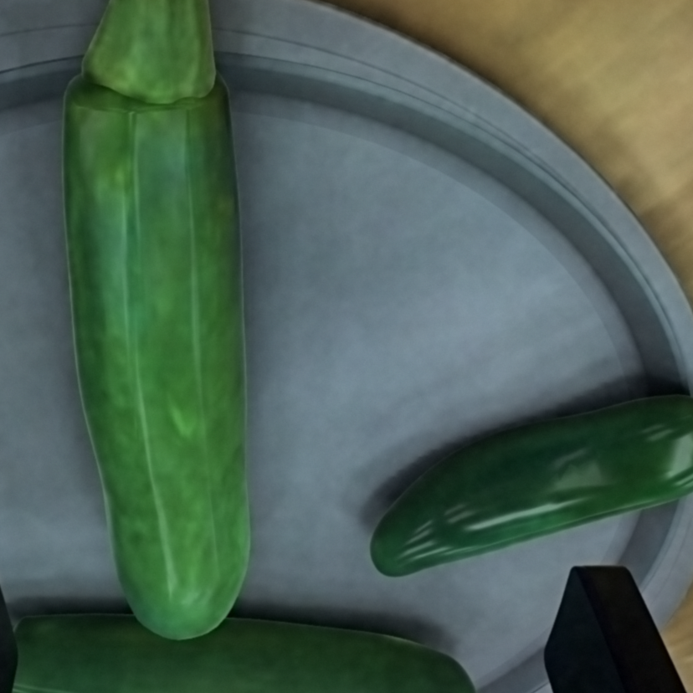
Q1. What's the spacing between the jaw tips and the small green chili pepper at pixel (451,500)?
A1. 126 millimetres.

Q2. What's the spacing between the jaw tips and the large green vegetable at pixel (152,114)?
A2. 82 millimetres.

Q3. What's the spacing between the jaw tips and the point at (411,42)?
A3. 111 millimetres.

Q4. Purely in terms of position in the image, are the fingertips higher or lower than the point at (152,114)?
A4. Lower.

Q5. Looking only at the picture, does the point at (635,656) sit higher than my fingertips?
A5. No.

